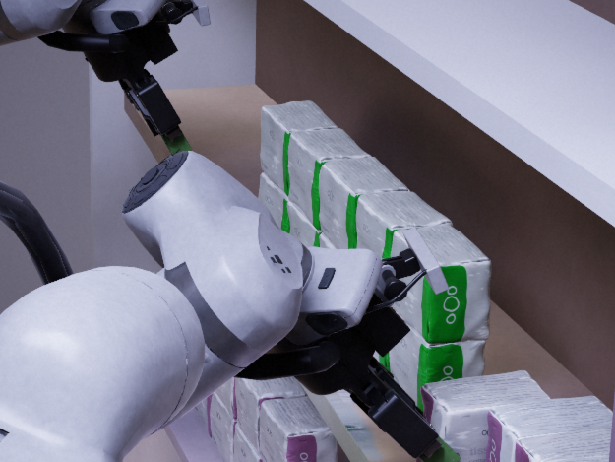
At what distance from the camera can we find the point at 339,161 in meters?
1.984

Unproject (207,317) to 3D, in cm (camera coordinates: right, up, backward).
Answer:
(-7.2, -6.2, -141.7)

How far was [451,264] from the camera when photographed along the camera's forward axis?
1728mm

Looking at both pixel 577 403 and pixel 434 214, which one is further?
pixel 434 214

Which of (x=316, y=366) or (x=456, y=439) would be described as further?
(x=456, y=439)

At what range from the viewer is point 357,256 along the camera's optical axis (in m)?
1.532

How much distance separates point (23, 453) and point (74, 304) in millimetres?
93

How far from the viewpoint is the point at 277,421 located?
7.225 feet

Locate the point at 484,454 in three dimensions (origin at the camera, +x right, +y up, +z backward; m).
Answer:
(0.147, -0.185, -1.636)

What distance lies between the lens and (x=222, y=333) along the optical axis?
1.420 meters

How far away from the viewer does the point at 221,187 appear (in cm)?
149.1

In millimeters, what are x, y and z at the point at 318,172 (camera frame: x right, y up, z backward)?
(11, 59, -1998)

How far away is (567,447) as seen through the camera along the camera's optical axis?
1551mm

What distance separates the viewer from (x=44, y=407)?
110.4 cm

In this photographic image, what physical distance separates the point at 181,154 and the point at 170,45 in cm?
80.3

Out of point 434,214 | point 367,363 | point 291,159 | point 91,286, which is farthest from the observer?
point 291,159

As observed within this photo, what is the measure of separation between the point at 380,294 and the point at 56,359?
0.511 meters

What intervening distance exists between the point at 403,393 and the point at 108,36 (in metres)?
0.765

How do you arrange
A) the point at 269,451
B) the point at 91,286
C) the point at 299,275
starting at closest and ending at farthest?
1. the point at 91,286
2. the point at 299,275
3. the point at 269,451

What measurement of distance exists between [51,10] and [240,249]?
786 mm

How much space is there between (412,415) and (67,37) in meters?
0.824

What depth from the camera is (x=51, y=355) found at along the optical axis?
110.6 centimetres

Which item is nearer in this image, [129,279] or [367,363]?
[129,279]
